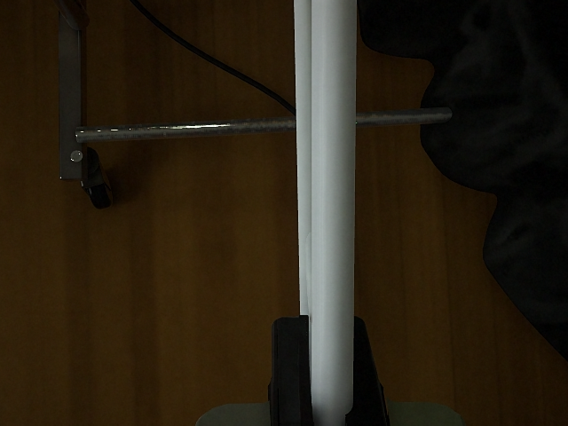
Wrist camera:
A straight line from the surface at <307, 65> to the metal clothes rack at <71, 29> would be 73.1 cm long.
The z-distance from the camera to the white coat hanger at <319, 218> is 11.0 cm.
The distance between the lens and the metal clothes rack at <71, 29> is 84.4 cm.
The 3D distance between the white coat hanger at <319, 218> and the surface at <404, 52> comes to 81.8 cm.
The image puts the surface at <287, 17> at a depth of 96.0 cm.
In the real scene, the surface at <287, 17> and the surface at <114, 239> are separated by 36.0 cm, point to point.
